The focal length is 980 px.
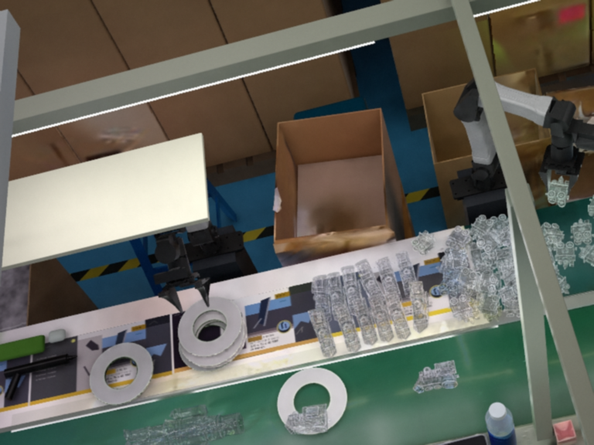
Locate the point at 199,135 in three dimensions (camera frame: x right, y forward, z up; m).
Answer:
(-0.247, 2.473, 0.220)

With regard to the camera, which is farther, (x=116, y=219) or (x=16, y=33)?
(x=116, y=219)

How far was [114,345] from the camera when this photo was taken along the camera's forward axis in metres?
2.914

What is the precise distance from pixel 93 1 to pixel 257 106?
31.35 inches

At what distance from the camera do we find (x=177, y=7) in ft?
11.129

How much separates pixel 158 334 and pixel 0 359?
0.507 m

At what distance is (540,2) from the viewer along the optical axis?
11.869 ft

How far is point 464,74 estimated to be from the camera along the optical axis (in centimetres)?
388.5

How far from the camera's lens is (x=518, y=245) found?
1727mm

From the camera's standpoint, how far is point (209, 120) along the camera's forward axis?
12.724 ft

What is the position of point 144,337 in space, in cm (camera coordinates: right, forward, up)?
(-45.9, 294.0, -34.5)

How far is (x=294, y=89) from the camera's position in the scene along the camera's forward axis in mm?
3786

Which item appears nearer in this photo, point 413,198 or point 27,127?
point 27,127

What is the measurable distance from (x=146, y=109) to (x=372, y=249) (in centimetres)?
129.4

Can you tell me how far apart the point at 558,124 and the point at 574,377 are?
1.231m

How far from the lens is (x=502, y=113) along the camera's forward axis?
1704mm

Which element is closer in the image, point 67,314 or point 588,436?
point 588,436
